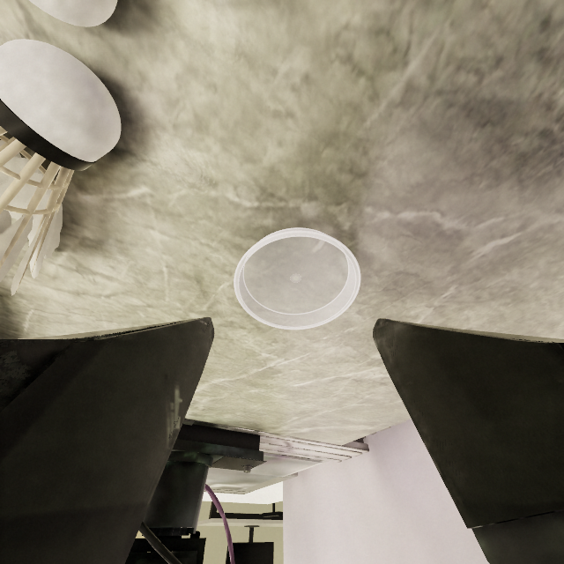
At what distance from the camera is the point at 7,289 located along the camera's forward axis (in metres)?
0.12

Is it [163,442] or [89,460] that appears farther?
[163,442]

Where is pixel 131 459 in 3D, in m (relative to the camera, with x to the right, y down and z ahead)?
(-0.039, 0.047, 0.053)

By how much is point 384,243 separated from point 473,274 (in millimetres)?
62

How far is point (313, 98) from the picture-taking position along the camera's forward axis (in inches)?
2.79

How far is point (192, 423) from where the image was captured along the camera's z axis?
262 mm

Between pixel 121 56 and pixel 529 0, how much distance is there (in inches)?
4.83

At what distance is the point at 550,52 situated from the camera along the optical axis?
0.07m

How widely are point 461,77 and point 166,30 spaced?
0.314 ft

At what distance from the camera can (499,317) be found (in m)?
0.14

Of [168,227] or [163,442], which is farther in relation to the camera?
[168,227]

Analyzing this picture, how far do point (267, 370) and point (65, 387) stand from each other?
0.16 m

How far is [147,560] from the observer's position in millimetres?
181

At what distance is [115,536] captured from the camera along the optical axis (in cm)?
4.9

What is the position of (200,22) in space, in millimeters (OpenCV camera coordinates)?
(-24, -77, 60)

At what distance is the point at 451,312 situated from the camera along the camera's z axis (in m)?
0.14

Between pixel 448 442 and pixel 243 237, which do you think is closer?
pixel 448 442
